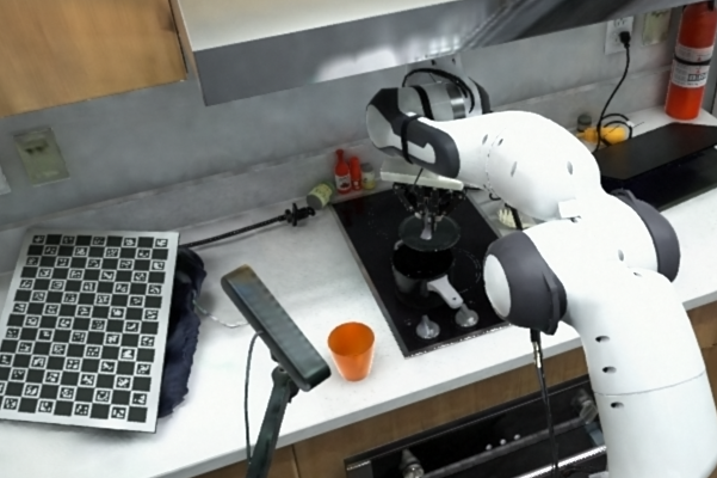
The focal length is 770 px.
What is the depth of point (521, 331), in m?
1.37
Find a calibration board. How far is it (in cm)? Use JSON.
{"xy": [56, 366], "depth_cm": 129.9}
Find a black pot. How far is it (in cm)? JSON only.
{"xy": [427, 288], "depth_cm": 138.3}
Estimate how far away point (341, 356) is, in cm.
124.2
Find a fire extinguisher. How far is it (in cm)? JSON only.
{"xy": [705, 17], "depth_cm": 174.4}
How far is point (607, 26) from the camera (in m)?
1.78
